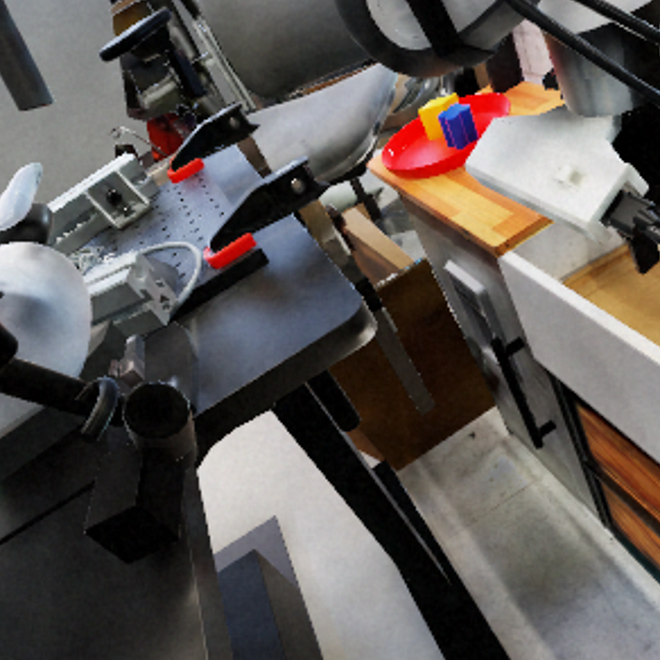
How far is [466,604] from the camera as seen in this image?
931 mm

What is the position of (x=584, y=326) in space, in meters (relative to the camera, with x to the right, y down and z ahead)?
(0.226, -0.001, 0.544)

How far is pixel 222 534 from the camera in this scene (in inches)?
56.33

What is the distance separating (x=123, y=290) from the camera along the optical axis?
478 millimetres

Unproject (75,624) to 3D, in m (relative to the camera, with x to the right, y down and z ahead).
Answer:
(-0.120, 0.145, 0.314)

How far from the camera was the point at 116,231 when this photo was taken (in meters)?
0.732

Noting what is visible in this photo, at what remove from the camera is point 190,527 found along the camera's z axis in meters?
0.333

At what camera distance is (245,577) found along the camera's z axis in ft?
3.511

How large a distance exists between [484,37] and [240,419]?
25.0 cm

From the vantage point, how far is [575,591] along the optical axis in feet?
2.910

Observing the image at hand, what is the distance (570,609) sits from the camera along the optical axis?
0.867 m

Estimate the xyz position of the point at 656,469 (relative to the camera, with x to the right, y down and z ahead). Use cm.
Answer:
(34.6, 14.6, 60.8)

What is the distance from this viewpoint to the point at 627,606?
82.3 cm
